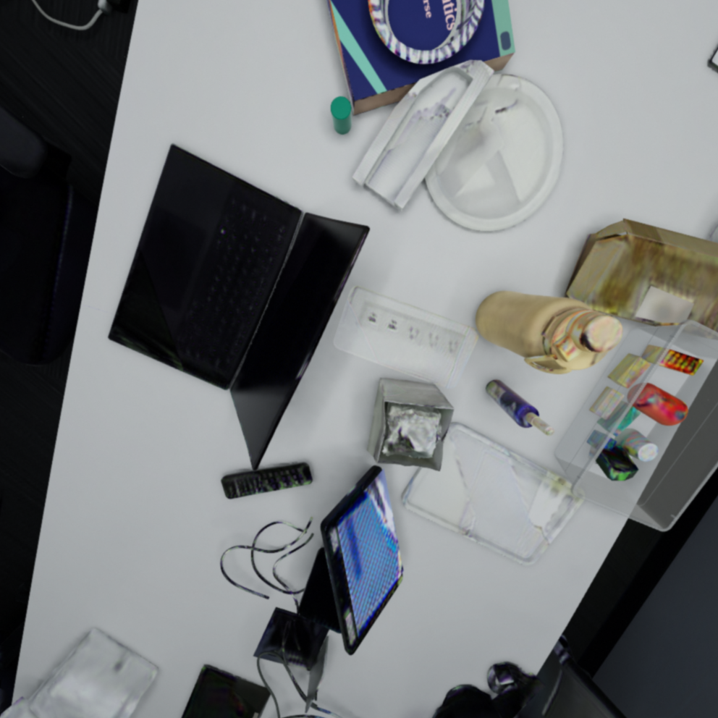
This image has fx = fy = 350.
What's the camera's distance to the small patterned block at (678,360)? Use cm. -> 60.8
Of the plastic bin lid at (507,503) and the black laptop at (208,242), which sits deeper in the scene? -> plastic bin lid
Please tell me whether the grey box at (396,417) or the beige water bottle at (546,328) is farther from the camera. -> grey box
